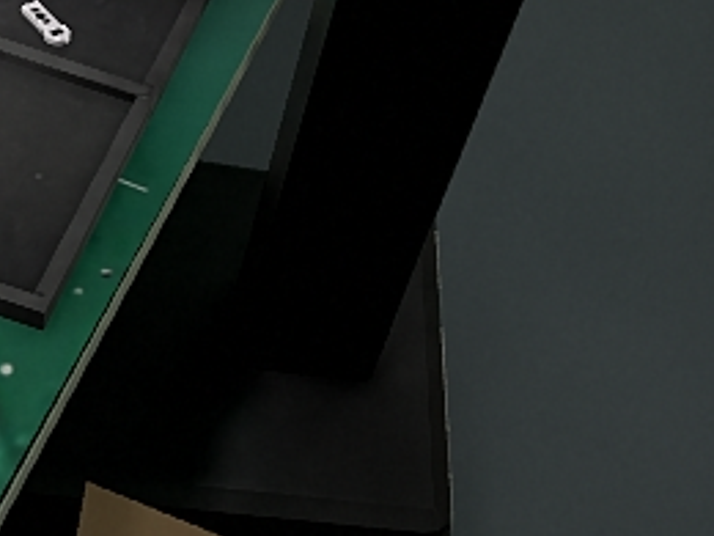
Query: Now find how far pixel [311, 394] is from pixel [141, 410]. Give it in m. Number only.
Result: 0.22
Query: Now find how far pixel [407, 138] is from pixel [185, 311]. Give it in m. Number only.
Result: 0.48
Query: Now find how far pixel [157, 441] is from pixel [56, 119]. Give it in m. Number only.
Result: 0.55
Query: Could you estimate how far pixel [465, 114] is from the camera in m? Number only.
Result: 1.62
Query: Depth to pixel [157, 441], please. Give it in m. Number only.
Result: 1.86
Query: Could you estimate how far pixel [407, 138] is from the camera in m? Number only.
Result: 1.64
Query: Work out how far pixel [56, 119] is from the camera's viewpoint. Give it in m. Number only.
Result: 1.43
